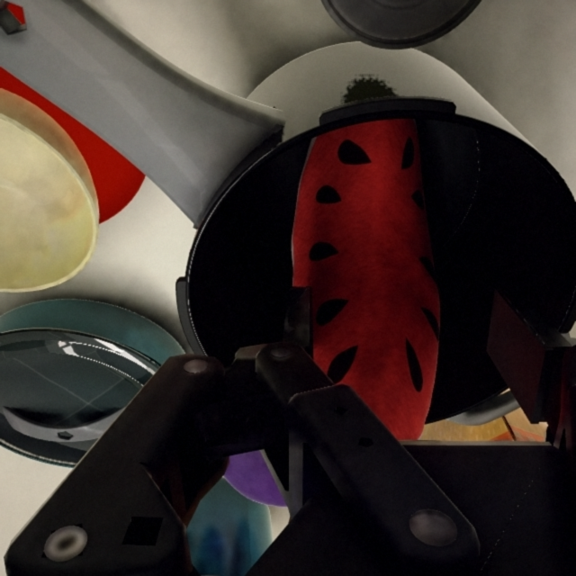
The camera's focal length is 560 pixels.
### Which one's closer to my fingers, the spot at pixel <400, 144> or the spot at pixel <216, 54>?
Should be the spot at pixel <400, 144>.

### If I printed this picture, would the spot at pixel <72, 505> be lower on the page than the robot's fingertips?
Yes.

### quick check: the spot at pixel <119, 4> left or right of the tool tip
Left, no doubt.

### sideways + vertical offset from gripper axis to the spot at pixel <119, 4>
To line the gripper up with the spot at pixel <119, 4> in its own frame, it should move 90 millimetres left and 88 millimetres up.

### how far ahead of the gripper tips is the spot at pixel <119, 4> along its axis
About 47 millimetres along the axis.

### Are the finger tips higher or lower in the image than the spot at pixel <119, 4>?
In the image, the finger tips appear lower than the spot at pixel <119, 4>.

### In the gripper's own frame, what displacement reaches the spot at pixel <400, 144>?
Move the gripper 2 millimetres right, 46 millimetres up and 29 millimetres forward.

